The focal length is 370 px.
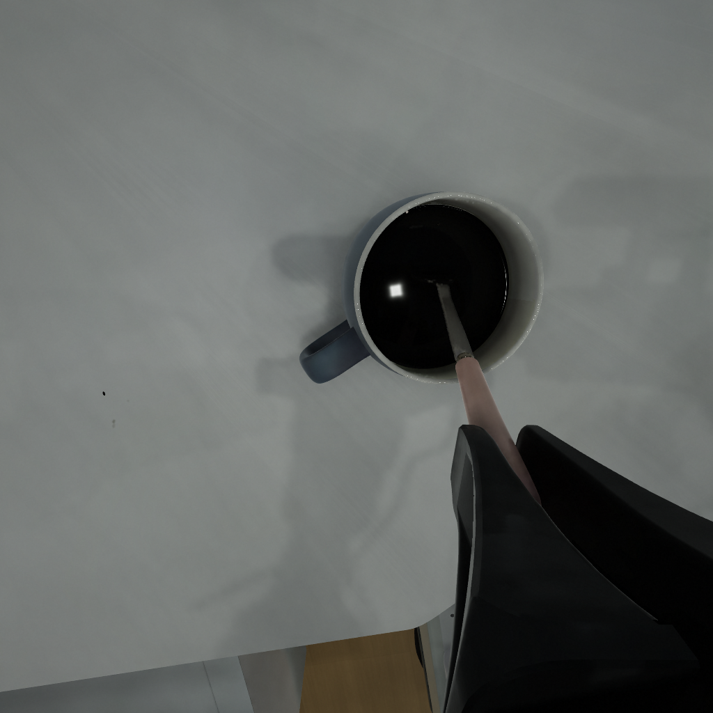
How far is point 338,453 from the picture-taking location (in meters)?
0.262

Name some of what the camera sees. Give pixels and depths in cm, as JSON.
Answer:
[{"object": "spoon", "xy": [482, 401], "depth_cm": 11.9}]

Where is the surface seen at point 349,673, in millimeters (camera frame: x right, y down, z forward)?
(-24, 1041, 1229)

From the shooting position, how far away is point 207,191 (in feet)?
0.741

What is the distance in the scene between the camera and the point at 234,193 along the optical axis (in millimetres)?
226

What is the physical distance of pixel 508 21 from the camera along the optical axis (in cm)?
21.0

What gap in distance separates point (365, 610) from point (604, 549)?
269 mm

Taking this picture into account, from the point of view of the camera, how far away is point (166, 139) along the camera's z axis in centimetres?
22.0

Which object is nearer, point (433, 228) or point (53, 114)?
point (433, 228)

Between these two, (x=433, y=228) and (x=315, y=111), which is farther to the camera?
(x=315, y=111)

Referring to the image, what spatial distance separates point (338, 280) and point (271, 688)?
973 millimetres

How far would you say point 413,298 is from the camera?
195mm

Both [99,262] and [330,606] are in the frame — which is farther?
[330,606]

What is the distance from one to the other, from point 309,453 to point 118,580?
0.582ft

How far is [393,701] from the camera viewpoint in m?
1.256

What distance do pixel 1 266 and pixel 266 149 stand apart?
0.180 metres

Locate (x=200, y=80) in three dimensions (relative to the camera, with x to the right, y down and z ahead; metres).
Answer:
(-0.089, -0.157, 0.214)

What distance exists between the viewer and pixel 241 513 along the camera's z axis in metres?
0.271
